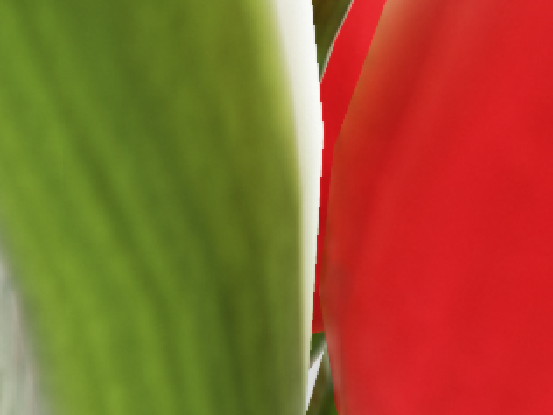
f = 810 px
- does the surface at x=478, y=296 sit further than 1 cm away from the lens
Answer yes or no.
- yes
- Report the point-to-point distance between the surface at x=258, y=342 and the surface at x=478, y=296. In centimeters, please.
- 1.4 cm
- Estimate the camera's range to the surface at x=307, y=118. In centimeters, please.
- 3.6 cm
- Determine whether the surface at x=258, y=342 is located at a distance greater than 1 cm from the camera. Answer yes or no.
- yes
